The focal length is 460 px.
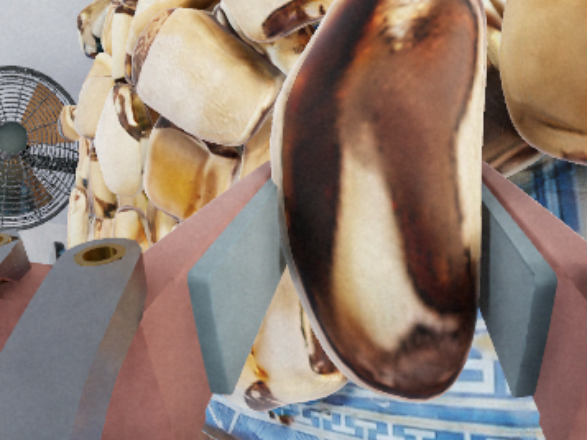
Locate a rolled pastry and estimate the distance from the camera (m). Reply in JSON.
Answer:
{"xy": [87, 40], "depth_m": 0.747}

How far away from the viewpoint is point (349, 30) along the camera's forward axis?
7.9 centimetres

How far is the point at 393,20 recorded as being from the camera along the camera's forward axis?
0.072 metres

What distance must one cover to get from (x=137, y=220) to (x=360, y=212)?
1.491 feet

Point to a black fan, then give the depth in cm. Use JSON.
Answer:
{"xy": [13, 183], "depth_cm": 100.1}

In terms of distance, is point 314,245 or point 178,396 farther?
point 314,245

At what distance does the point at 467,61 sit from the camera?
2.59 inches

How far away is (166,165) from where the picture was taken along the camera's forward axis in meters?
0.419

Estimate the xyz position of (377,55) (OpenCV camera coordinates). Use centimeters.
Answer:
(1.4, -2.8, 7.2)

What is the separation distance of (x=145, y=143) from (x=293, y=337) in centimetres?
25.5

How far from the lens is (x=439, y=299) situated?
6.9 centimetres

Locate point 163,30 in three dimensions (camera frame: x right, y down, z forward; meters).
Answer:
(-0.106, -0.143, 0.325)

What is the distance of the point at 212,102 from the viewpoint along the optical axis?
0.328 m

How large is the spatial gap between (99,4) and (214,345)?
0.869 metres

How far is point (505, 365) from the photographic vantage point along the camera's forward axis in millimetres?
59

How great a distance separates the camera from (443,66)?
66mm

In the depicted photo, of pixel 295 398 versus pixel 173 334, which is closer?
pixel 173 334

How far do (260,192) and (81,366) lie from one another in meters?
0.061

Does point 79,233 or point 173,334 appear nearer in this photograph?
point 173,334
